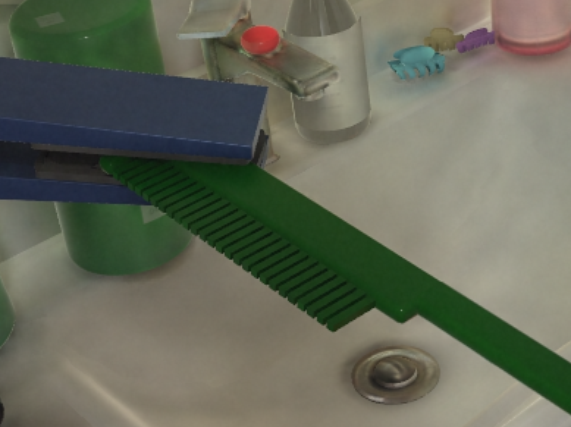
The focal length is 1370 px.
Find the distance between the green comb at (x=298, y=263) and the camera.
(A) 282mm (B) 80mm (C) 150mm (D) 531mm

A

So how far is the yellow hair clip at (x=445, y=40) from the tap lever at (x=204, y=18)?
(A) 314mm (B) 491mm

A

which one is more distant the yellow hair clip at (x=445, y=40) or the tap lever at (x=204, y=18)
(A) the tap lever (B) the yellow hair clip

B

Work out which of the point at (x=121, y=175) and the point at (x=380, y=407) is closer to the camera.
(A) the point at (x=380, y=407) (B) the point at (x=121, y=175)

B

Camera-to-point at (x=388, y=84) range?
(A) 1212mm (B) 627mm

A

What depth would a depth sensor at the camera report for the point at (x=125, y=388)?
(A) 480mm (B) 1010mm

B

